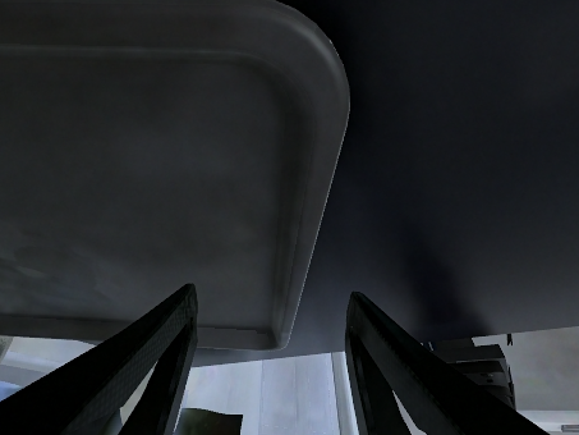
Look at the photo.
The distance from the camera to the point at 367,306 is 3 inches.
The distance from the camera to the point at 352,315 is 4 inches.
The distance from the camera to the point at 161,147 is 4 inches.
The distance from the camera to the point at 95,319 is 10 inches.
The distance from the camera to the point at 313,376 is 48 inches.
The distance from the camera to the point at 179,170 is 4 inches.
